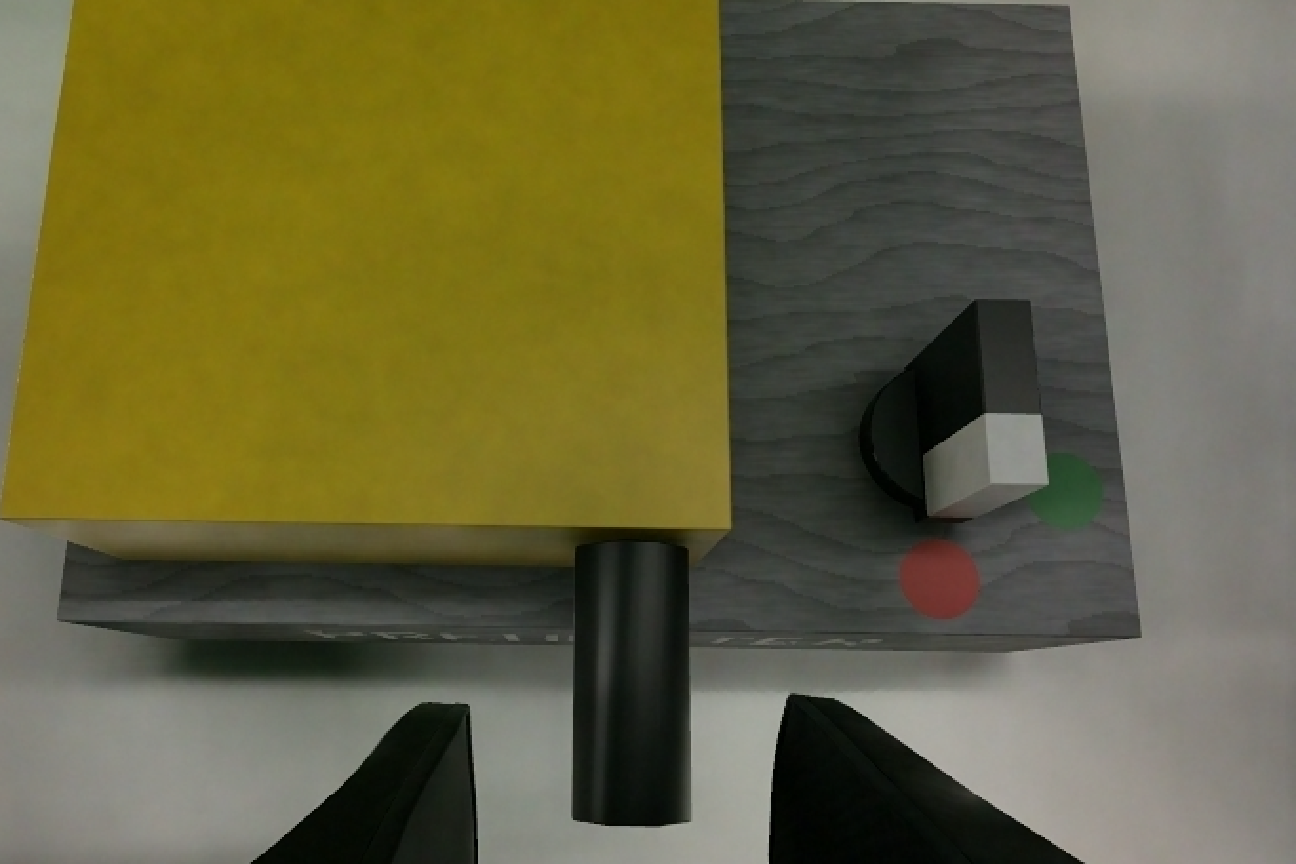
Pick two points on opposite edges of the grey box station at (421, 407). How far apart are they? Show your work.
True span ≈ 16.7 cm
Opposite edges: (13, 407), (1115, 407)
Span in pixels = 1115 − 13 = 1102 px
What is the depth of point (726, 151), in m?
0.152
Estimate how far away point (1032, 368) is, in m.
0.117
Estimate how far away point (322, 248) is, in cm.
11.3
